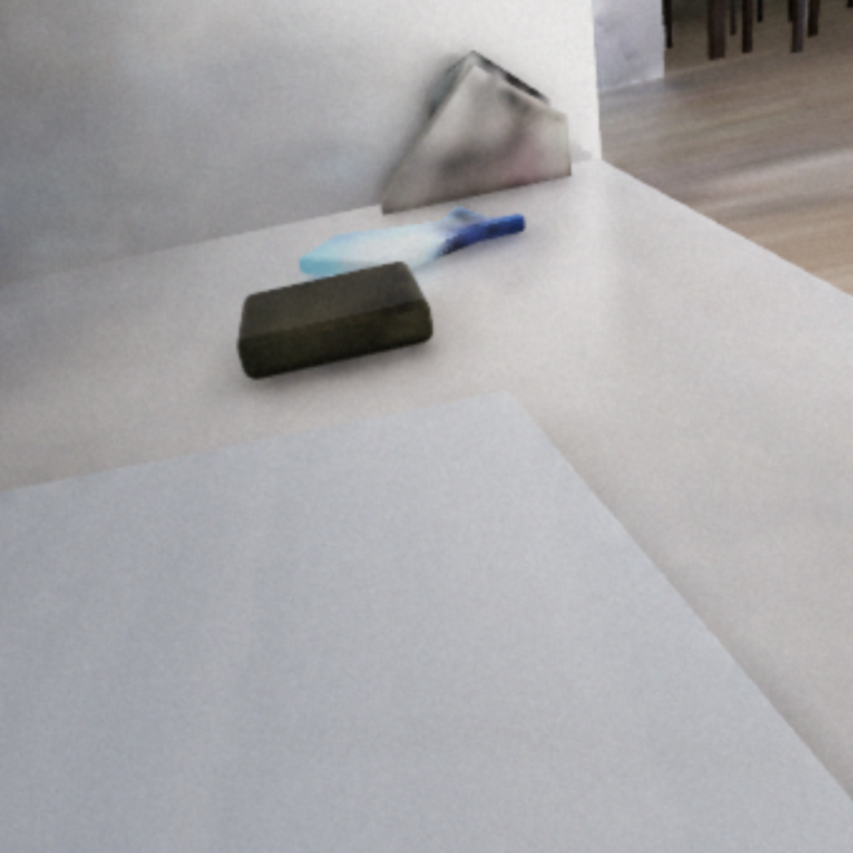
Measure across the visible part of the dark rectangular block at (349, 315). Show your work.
Physical span ≈ 6.7 cm
Edges: (236, 340), (424, 299)
Span in the image = √((424 − 236)² + (340 − 299)²) = 192 px
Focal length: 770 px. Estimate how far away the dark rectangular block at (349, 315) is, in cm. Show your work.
Depth = focal length × physical span ÷ span in the image = 770 × 6.7 ÷ 192 = 26.9 cm
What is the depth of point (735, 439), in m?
0.184
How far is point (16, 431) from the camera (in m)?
0.284
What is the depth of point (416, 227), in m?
0.383
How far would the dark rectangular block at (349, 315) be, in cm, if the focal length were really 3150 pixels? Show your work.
Depth = focal length × physical span ÷ span in the image = 3150 × 6.7 ÷ 192 = 109.9 cm
